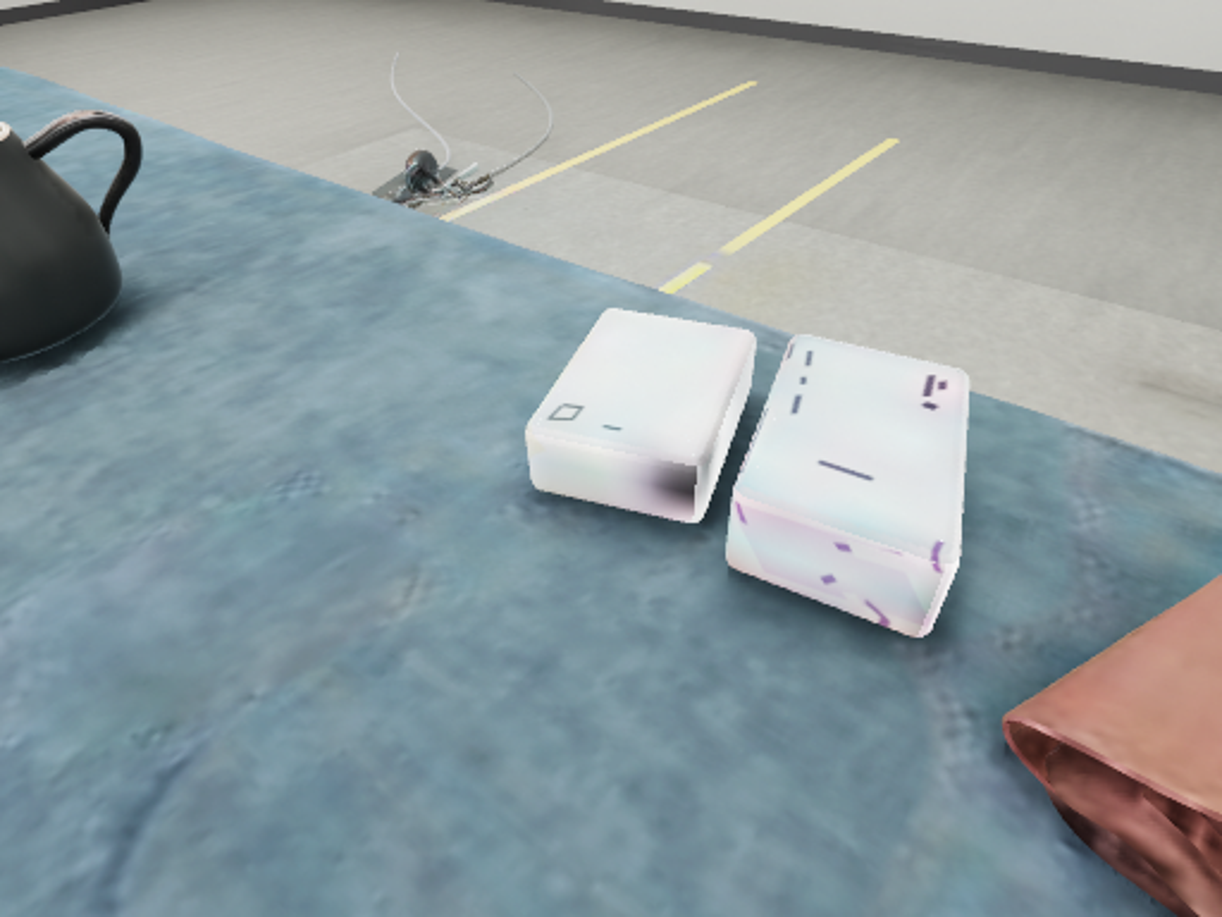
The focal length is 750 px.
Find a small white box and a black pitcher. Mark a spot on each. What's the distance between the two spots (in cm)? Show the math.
Small white box: pixel (643, 442), depth ≈ 19.8 cm
Black pitcher: pixel (53, 294), depth ≈ 27.1 cm
Difference across the image ≈ 21.8 cm
Depth difference = 27.1 − 19.8 = 7.3 cm
Straight-line distance = √(difference across the image² + depth difference²) = √(21.8² + 7.3²) = 23.0 cm
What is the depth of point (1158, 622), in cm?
16.6
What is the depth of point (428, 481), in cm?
22.5
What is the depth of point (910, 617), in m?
0.173
